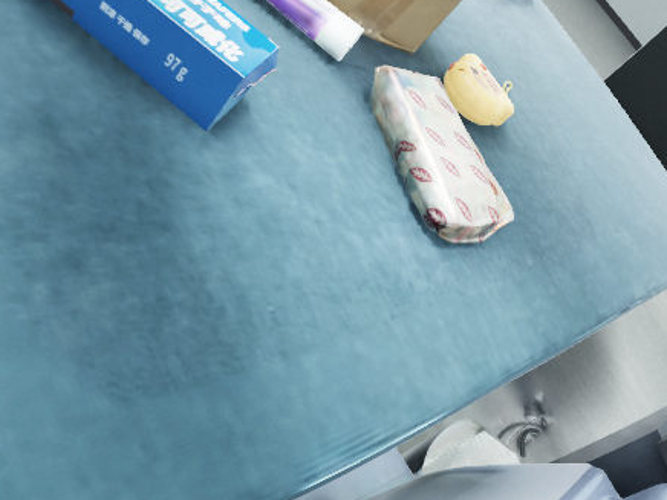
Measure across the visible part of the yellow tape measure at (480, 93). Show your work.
Real size ~ 7.6 cm
Edges: (449, 68), (509, 117)
Apparent size = sqrt((509 - 449)**2 + (117 - 68)**2) = 77 px
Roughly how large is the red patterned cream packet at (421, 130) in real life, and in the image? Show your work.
Real size ~ 15.6 cm
Edges: (384, 65), (483, 241)
Apparent size = sqrt((483 - 384)**2 + (241 - 65)**2) = 202 px
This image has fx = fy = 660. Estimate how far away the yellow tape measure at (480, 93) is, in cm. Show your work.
Depth = focal length * real size / apparent size = 660 * 7.6 / 77 = 65.1 cm
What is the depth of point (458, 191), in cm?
46.7
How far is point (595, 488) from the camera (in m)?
0.489
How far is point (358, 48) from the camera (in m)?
0.571
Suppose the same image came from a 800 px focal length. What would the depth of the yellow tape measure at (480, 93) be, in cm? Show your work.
Depth = focal length * real size / apparent size = 800 * 7.6 / 77 = 79.0 cm
